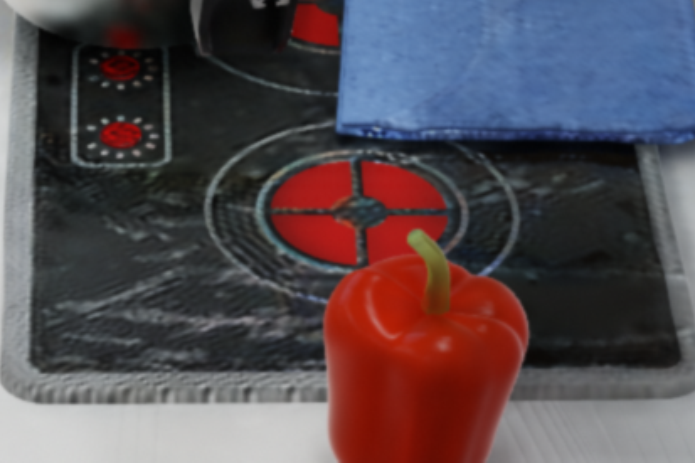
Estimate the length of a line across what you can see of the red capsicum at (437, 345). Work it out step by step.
Actual span ≈ 5.1 cm
Endpoints: (324, 345), (526, 345)
Span in the image = 526 - 324 = 202 px
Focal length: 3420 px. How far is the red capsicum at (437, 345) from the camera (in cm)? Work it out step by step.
Depth = focal length * actual span / span in the image = 3420 * 5.1 / 202 = 86.3 cm
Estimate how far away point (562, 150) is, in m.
1.020
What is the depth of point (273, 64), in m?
1.053
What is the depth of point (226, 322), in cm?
94.4
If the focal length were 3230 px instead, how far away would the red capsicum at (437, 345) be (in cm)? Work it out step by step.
Depth = focal length * actual span / span in the image = 3230 * 5.1 / 202 = 81.5 cm
